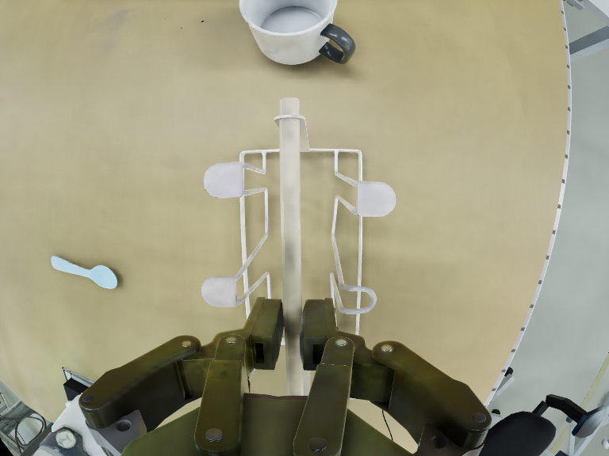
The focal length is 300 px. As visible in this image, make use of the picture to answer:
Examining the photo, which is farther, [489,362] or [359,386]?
[489,362]

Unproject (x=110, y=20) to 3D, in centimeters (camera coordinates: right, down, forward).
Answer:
(-29.2, -31.3, 29.9)

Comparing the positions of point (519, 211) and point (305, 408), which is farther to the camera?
point (519, 211)

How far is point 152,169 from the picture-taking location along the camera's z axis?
1.094 ft

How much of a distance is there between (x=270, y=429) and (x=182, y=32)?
1.374 feet

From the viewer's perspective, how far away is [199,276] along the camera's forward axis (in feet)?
1.157

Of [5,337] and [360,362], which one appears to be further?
[5,337]

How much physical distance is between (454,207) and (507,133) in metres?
0.131

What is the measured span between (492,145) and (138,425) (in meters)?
0.419

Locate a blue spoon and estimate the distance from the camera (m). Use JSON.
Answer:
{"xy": [107, 276], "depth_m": 0.356}

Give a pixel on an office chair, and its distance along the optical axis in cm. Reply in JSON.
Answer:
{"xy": [525, 425], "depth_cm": 70.9}

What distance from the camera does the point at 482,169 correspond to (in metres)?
0.321

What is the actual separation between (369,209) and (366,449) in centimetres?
13.0

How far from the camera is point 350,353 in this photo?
0.106m

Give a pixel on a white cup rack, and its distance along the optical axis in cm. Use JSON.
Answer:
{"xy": [219, 295], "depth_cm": 18.1}

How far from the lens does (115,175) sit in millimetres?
336

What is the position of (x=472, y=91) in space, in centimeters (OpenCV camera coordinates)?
(21.3, -17.4, 30.6)

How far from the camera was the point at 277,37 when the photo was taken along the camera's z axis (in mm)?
233

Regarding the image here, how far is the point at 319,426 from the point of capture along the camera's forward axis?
0.064m

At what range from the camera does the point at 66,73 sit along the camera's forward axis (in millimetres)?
312
